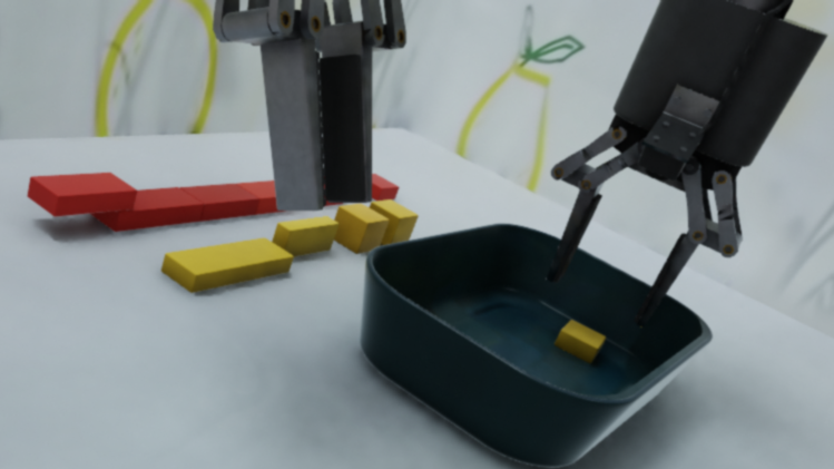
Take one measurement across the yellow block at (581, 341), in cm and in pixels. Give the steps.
Actual size ≈ 2.9 cm
Endpoints: (560, 331), (598, 350)
Apparent size = √((598 − 560)² + (350 − 331)²) = 42 px
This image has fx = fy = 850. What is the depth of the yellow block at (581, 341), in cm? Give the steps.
Distance = focal length × actual size ÷ apparent size = 850 × 2.9 ÷ 42 = 58.7 cm
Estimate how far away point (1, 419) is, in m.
0.34
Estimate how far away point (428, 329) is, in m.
0.44
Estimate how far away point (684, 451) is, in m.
0.52
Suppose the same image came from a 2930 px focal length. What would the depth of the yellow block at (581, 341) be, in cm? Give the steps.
Distance = focal length × actual size ÷ apparent size = 2930 × 2.9 ÷ 42 = 202.3 cm
